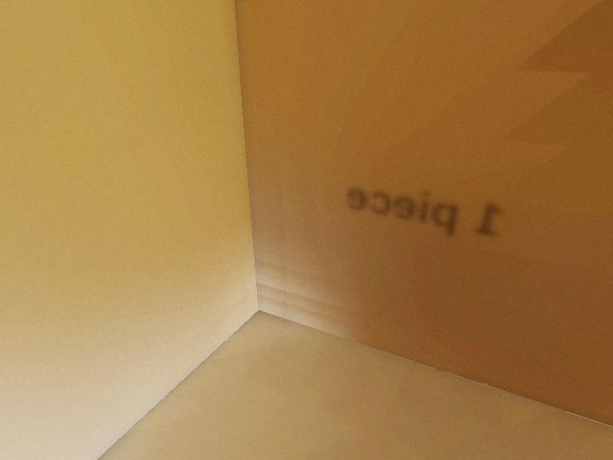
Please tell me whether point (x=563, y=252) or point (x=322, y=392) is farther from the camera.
Point (x=322, y=392)
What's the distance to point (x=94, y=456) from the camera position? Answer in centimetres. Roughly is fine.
39 cm
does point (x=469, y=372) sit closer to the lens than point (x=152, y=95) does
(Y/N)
N
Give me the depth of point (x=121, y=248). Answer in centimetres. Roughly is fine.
36 cm
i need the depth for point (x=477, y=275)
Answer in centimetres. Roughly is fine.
41 cm
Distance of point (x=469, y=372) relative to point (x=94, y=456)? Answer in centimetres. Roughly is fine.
38 cm
